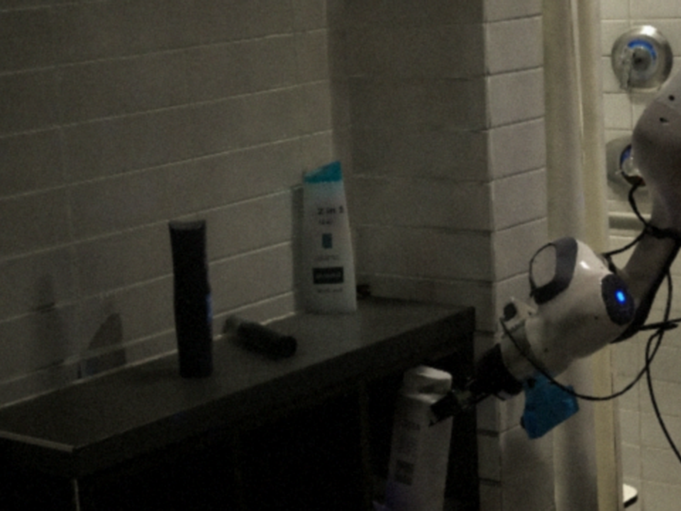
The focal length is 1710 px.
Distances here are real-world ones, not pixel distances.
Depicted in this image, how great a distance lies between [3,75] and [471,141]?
2.339ft

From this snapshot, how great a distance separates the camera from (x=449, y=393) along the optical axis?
2327 millimetres

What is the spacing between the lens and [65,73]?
2120mm

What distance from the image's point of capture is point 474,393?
2.340 meters

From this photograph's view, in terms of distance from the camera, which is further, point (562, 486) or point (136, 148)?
point (562, 486)

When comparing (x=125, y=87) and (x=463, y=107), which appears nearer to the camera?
(x=125, y=87)

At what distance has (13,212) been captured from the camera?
2072mm

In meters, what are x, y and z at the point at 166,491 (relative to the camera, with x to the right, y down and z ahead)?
(-0.223, 0.303, 2.191)

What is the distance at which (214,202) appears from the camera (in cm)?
235.0

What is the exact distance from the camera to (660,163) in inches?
90.12

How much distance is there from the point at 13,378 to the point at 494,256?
2.418 feet

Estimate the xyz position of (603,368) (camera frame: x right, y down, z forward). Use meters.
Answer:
(0.405, 0.173, 2.644)

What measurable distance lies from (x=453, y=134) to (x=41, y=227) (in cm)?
64.9

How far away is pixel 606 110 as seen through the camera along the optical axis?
3.523 m

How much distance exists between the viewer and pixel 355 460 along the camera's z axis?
7.606 ft

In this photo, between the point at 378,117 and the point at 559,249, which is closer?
the point at 559,249

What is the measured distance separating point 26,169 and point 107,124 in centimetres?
14.5
